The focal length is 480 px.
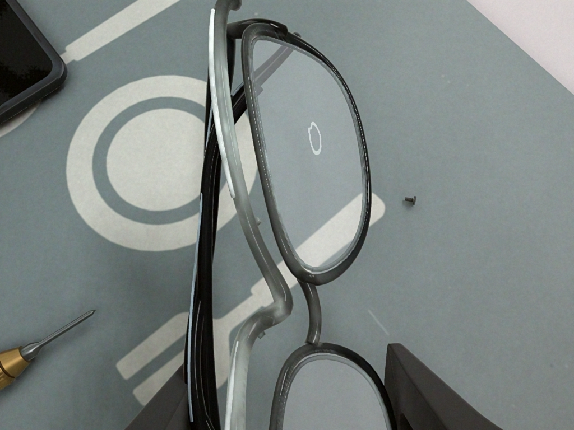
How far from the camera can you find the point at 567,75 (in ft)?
0.649

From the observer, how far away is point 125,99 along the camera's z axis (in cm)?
19.3

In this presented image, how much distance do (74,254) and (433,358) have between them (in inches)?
5.17

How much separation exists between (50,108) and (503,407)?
0.199 metres

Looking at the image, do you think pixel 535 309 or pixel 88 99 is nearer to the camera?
pixel 535 309

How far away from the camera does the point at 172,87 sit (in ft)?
0.638

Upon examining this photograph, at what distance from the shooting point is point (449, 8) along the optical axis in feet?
0.674

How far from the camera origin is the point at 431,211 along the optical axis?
178 mm

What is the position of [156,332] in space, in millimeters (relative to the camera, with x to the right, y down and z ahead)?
(-45, 40, 165)

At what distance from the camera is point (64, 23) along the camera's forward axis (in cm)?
20.4

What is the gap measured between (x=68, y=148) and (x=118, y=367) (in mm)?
86

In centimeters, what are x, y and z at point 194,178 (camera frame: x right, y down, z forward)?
(-3.5, -1.4, 18.2)

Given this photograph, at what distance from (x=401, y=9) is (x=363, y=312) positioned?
13.0 cm

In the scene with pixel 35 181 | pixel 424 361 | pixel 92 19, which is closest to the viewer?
pixel 424 361

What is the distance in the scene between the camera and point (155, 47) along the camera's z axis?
0.657 ft

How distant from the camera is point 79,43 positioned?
0.201 m

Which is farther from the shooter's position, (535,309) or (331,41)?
(331,41)

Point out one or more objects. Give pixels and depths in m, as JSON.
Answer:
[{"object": "gold precision screwdriver", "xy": [11, 357], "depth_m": 0.153}, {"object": "black framed glasses", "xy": [297, 190], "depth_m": 0.101}]
